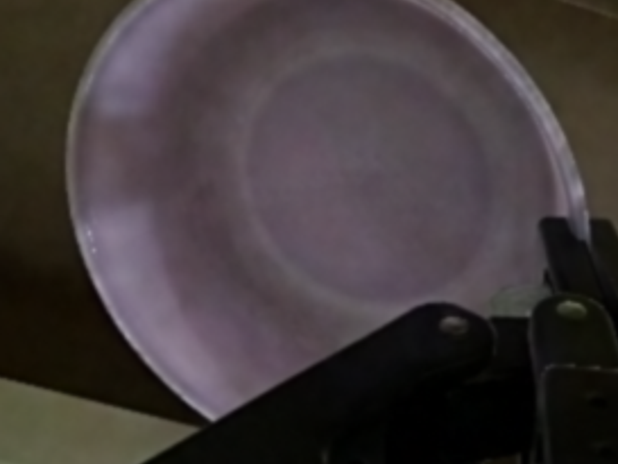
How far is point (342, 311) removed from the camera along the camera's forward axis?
221 mm

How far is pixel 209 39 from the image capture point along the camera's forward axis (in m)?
0.20

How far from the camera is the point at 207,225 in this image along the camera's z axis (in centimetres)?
22.3

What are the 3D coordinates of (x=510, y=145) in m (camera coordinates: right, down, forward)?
(0.046, -0.019, 0.184)

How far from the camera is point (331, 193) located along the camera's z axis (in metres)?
0.21

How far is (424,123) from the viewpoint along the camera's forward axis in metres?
0.19

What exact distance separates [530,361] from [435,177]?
8.4cm

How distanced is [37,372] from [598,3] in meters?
0.35

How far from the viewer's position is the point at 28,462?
204 millimetres

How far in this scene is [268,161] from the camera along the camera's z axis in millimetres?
214

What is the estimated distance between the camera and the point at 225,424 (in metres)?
0.10

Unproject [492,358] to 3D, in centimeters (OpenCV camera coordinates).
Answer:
(2.6, 1.8, 11.6)

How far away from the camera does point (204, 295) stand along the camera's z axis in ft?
0.72

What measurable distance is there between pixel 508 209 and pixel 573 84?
0.656 ft

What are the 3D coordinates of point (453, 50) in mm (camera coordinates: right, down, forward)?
(32, -39, 180)
